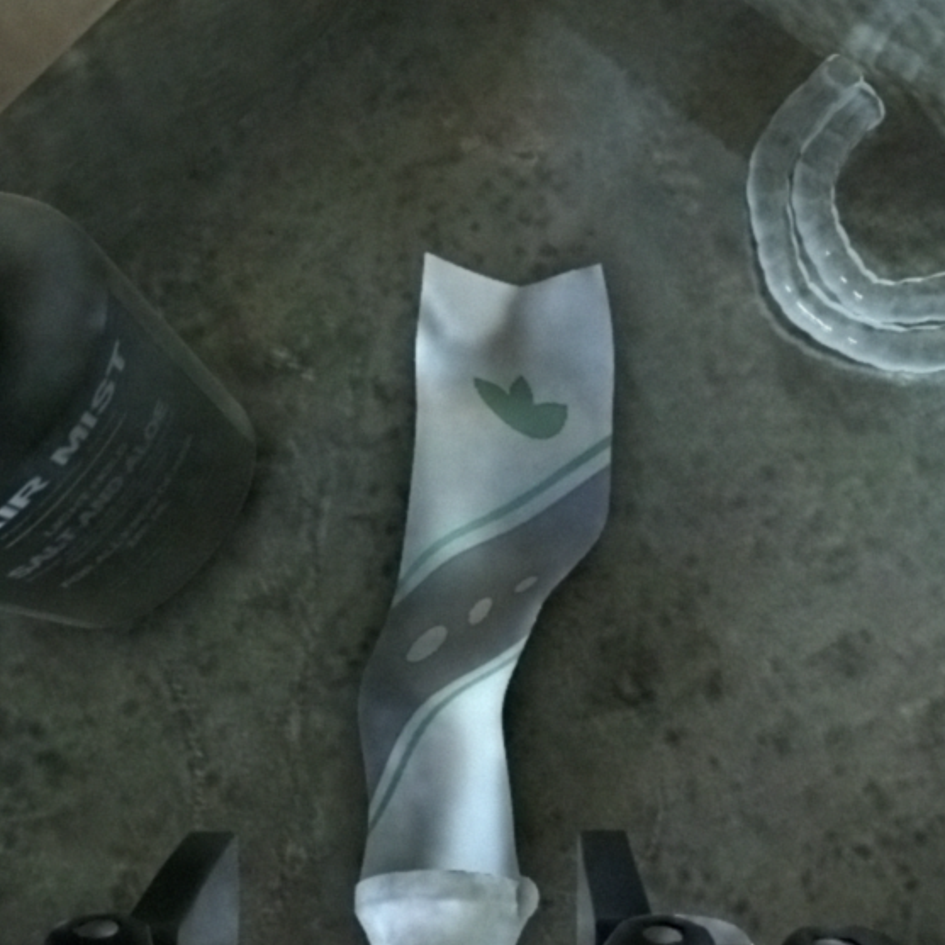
Operator: How far ahead along the tool axis is the white toothpaste tube at 491,543 from the TCP?
(A) 2 inches
(B) 1 inch
(C) 3 inches
Robot: C
Operator: How far ahead along the tool axis is the clear dental retainer at 774,212 from the TCP?
(A) 4 inches
(B) 17 inches
(C) 2 inches
(D) 8 inches
Robot: A
Operator: How far ahead along the tool axis is the point at 713,827 from the TCP?
(A) 3 inches
(B) 1 inch
(C) 2 inches
Robot: A
